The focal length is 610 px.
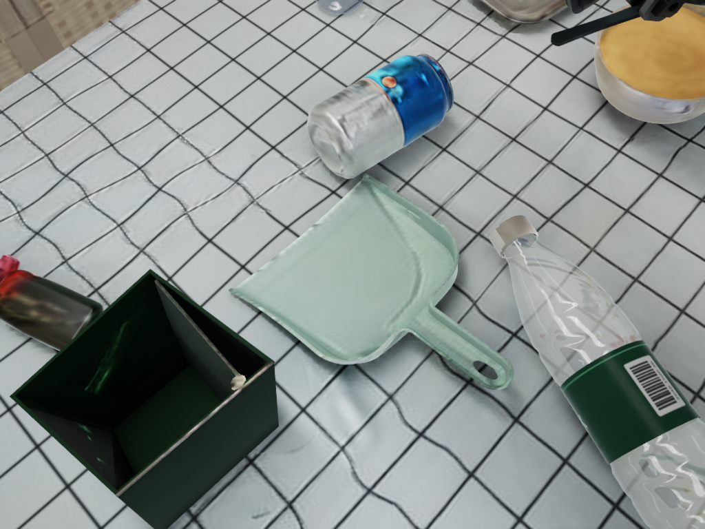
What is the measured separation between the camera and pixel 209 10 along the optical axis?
0.642 m

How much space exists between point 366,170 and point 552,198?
0.156 meters

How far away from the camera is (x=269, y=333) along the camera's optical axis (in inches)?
17.98

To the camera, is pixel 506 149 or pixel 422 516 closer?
pixel 422 516

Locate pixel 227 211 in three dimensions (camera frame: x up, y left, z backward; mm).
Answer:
(45, 105, -513)

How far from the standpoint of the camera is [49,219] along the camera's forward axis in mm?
520

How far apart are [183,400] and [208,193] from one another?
18.2 centimetres

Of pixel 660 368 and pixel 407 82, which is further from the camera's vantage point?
pixel 407 82

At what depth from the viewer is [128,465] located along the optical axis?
0.410 metres

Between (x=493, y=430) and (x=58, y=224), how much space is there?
1.277ft

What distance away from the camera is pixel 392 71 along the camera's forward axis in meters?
0.490

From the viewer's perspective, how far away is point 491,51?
58.4 centimetres

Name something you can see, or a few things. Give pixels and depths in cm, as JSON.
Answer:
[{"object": "light green dustpan", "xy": [401, 255], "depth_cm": 47.9}, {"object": "black spoon", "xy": [590, 28], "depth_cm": 40.2}, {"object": "dark green open box", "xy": [111, 397], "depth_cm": 40.3}, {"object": "clear bottle", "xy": [639, 454], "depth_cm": 34.8}]

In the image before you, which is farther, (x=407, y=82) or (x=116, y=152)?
(x=116, y=152)

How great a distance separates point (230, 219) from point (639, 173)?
1.121 ft

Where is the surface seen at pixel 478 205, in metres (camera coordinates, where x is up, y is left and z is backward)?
(0.048, -0.103, -0.499)

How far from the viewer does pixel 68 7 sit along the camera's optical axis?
820 mm

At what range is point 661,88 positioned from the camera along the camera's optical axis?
47.8 centimetres
